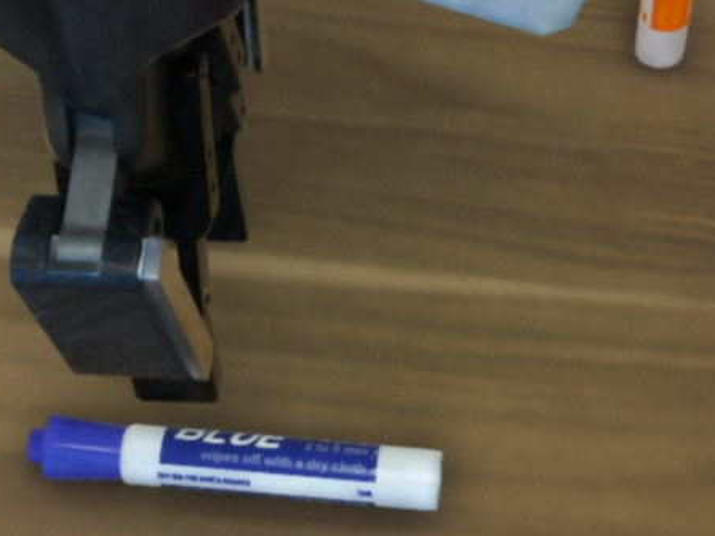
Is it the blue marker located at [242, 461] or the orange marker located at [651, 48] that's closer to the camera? The nearer one is the blue marker.
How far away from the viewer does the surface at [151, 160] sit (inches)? About 14.0 in.
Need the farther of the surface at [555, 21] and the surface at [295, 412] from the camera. The surface at [295, 412], it's more distant.
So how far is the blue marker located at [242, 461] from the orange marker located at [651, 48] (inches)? 8.7 in
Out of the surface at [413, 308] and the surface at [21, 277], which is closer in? Should be the surface at [21, 277].
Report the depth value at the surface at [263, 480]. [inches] 19.1 in, roughly.
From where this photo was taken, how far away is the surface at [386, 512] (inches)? Its depth is about 19.3 in.
